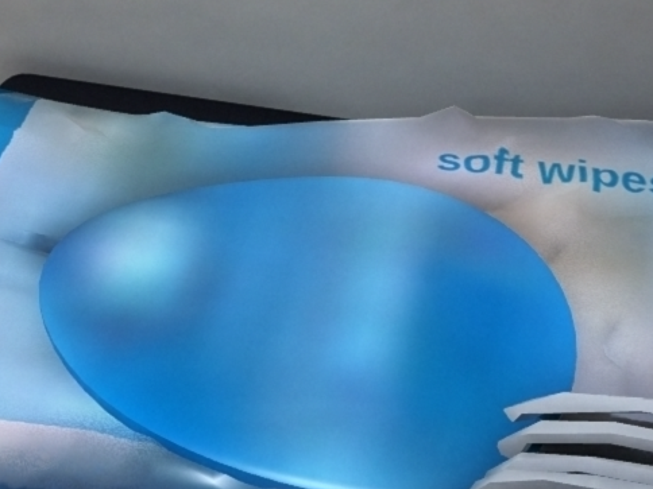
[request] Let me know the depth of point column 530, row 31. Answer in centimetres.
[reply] 42 cm.
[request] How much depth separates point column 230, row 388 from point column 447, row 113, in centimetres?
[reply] 6 cm.
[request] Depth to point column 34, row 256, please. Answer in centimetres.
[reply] 35 cm.
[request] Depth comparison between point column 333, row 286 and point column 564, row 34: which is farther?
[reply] Point column 564, row 34.
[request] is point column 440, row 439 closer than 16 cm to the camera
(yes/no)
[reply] No.
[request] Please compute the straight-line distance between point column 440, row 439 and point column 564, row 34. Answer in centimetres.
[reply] 13 cm.
